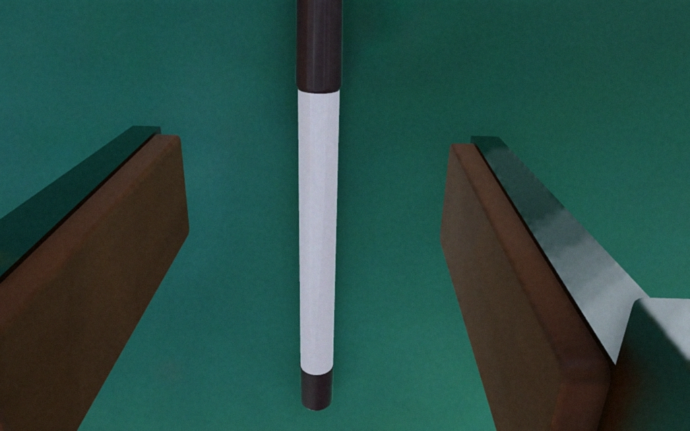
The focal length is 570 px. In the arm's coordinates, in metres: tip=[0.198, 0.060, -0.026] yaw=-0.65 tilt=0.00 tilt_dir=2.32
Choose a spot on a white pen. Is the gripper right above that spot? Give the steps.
White pen: at (320, 219)
Where the gripper would land: (326, 121)
Error right in the picture ≈ -0.001 m
Error up in the picture ≈ -0.021 m
Picture right, in the arm's axes = (cos(yaw), sin(yaw)) = (cos(-0.65), sin(-0.65)) = (0.796, -0.605)
Picture up, in the arm's axes = (-sin(yaw), cos(yaw)) = (0.605, 0.796)
Move = error right · picture right + error up · picture up = -0.001 · (0.796, -0.605) + (-0.021) · (0.605, 0.796) = (-0.014, -0.016) m
New position = tip + move = (0.198, 0.060) + (-0.014, -0.016) = (0.184, 0.044) m
Length of the move = √((-0.014)² + (-0.016)²) = 0.021 m
Lined up (within 0.02 m)? 0.021 ≥ 0.02, so no
